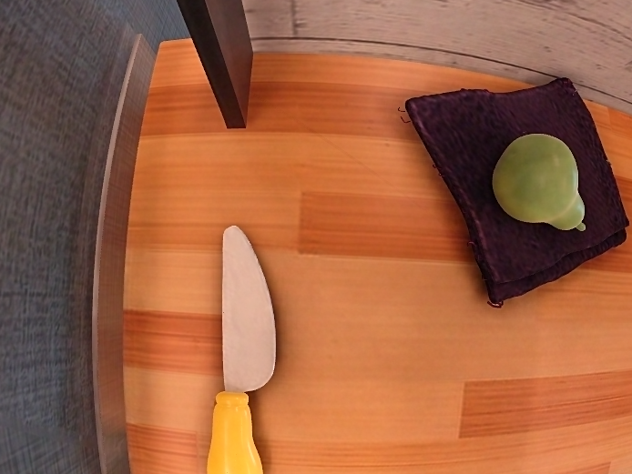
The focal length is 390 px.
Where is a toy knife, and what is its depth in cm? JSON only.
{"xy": [236, 457], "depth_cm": 15.7}
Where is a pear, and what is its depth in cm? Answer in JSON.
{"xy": [536, 172], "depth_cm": 12.9}
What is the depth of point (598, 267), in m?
0.18
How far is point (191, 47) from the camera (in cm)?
18.0
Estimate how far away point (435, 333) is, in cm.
17.7
